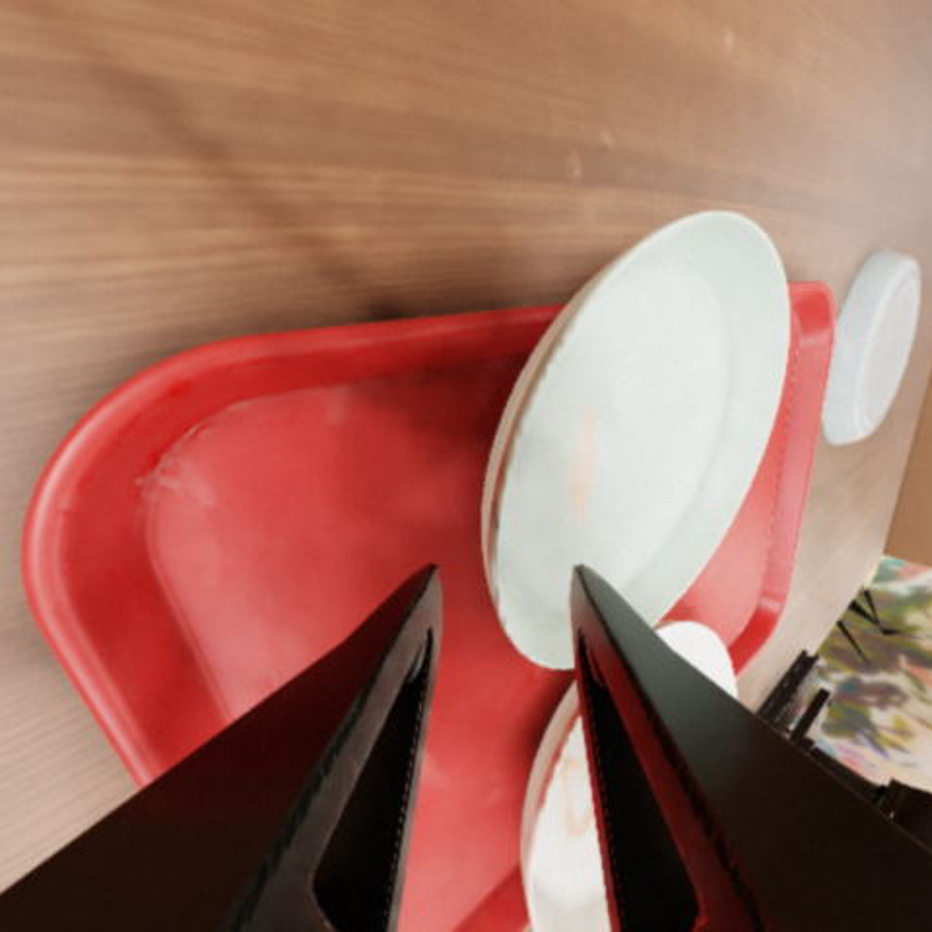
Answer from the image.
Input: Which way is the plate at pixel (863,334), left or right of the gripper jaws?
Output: right
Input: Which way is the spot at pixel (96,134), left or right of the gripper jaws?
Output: left
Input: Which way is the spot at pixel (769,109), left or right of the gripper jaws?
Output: right
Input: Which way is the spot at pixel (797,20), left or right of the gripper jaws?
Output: right
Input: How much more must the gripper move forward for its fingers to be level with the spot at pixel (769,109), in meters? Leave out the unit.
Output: 0.196
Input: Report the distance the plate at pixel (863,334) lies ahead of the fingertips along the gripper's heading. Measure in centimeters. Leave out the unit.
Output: 26.5
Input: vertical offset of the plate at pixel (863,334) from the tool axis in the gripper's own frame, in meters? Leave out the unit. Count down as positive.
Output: -0.022
